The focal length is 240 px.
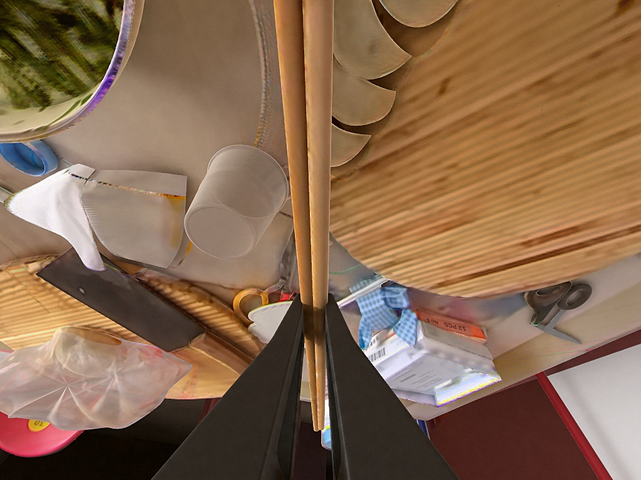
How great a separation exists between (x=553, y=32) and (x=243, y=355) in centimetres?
46.2

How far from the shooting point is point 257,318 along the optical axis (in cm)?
35.0

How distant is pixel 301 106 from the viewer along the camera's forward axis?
0.061m

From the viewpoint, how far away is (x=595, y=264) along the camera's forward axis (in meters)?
0.235

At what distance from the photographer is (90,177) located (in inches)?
7.44

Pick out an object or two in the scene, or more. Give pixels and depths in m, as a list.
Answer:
- dark cleaver (159, 328): 0.341 m
- wooden chopsticks (323, 46): 0.053 m
- wooden chopstick (291, 105): 0.060 m
- paper tissue (153, 214): 0.220 m
- clear plastic cup (231, 200): 0.158 m
- white box (457, 340): 0.323 m

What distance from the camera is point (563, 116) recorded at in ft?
0.538

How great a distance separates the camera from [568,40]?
0.141 meters

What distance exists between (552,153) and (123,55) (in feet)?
0.856

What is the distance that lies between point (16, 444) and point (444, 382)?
1.305 m

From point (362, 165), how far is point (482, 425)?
6.314ft

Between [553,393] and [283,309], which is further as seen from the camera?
[553,393]

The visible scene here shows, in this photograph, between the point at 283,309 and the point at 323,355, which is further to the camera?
the point at 283,309

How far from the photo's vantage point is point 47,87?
0.121m

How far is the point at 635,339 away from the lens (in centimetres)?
104.6

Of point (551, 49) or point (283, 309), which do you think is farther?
point (283, 309)

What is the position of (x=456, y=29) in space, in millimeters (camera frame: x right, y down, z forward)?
(79, -123, 141)

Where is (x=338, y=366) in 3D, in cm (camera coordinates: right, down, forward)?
(0.5, 3.5, 6.7)
